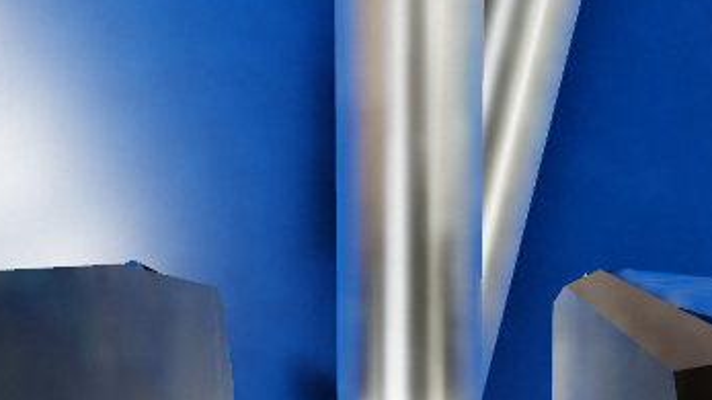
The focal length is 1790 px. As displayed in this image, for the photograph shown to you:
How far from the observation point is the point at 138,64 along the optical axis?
0.119 metres

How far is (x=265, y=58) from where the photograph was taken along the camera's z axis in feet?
0.388

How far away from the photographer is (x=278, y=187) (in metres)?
0.121

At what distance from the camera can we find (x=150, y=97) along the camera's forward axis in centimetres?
12.0

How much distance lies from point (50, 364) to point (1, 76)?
6.1 centimetres

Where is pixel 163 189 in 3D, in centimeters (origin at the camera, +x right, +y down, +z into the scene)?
(-1.3, -0.1, 12.1)

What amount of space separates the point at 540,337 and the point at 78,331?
0.062m

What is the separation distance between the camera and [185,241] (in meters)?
0.122

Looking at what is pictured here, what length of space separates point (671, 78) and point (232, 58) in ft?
0.095

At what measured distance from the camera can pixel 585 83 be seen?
118 mm

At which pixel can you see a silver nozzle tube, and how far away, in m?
(397, 323), 0.103 m

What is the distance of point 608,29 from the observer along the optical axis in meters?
0.116

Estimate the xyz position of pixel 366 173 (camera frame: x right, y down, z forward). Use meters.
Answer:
(0.001, -0.002, 0.102)

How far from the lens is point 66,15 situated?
0.118m
